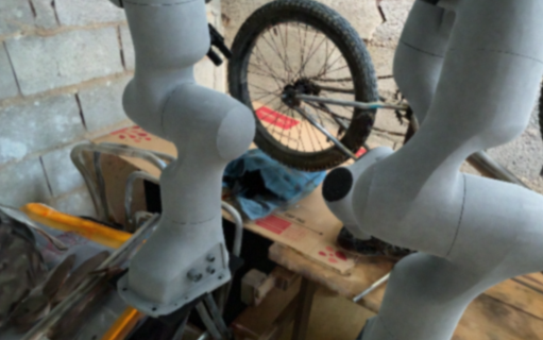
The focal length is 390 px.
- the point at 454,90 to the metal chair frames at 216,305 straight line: 113.0 centimeters.
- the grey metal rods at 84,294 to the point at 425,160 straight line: 90.4 centimeters.
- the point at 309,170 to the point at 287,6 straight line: 47.4 centimeters.
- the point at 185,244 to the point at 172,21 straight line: 39.5 centimeters.
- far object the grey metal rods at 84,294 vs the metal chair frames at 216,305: The metal chair frames.
